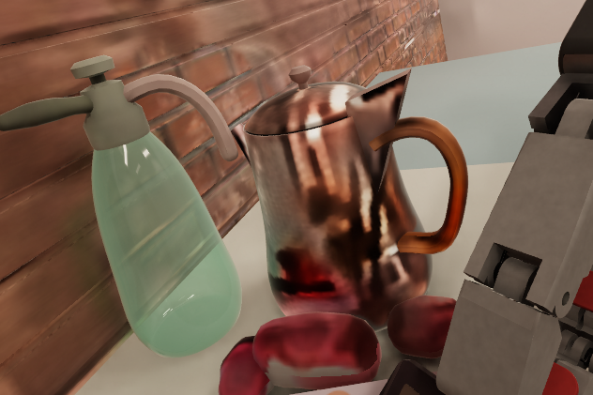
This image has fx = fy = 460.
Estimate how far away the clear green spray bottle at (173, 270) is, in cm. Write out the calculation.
True size ≈ 19.7 cm
Opposite edges: (131, 142), (200, 350)
Size in pixels = √((200 − 131)² + (350 − 142)²) = 219 px
Distance from the camera = focal length × true size ÷ size in pixels = 460 × 19.7 ÷ 219 = 41.4 cm
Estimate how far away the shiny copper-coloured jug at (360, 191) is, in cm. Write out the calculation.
True size ≈ 17.4 cm
Opposite edges: (262, 217), (467, 165)
Size in pixels = √((467 − 262)² + (217 − 165)²) = 211 px
Distance from the camera = focal length × true size ÷ size in pixels = 460 × 17.4 ÷ 211 = 37.9 cm
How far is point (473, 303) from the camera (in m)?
0.192
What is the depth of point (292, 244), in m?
0.381
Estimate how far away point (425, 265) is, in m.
0.403
